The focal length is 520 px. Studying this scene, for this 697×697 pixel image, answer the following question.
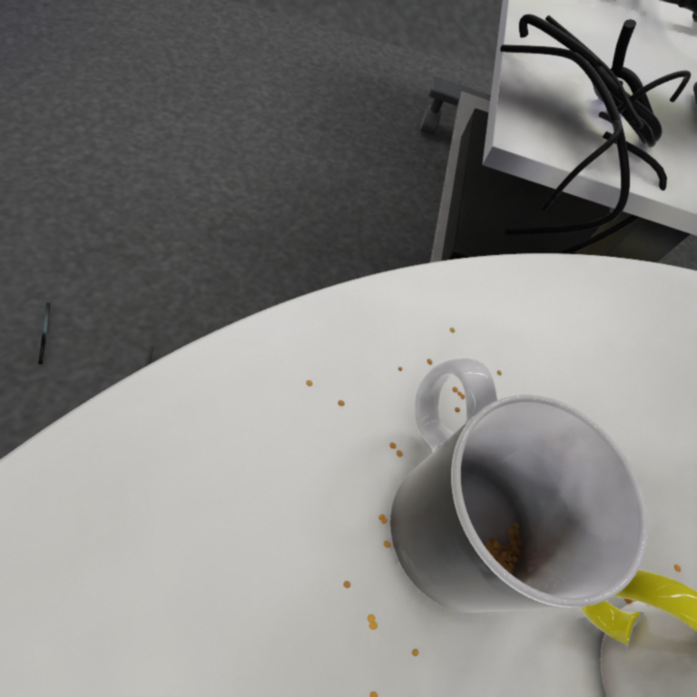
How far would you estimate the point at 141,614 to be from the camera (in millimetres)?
252

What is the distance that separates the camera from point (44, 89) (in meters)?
1.376

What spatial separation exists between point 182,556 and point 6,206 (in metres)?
1.232

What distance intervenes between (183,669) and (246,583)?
0.046m

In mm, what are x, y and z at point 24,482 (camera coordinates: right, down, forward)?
(-169, 70, 269)

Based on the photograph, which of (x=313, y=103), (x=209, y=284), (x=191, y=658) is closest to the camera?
(x=191, y=658)

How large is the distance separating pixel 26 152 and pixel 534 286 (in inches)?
52.82

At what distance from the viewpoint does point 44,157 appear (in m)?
1.271

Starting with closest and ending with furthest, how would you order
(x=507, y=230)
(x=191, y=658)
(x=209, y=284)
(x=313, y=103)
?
(x=191, y=658) < (x=507, y=230) < (x=209, y=284) < (x=313, y=103)

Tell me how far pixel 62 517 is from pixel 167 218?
1109mm

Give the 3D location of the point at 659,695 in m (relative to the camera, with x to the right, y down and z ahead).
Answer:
(0.145, 0.162, 0.241)

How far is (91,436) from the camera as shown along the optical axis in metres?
0.287

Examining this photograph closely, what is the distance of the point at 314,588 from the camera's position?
0.897 feet

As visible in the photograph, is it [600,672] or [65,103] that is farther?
[65,103]

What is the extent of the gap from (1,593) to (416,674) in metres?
0.207

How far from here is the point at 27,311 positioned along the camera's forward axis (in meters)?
1.075

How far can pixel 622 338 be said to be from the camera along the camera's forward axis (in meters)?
0.402

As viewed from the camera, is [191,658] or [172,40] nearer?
[191,658]

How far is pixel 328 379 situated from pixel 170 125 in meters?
1.326

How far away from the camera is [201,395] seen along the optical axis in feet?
1.021

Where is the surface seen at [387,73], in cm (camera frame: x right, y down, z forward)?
(12.7, -90.9, 170.2)

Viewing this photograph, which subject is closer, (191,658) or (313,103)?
(191,658)

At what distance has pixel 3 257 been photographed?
1.123 m
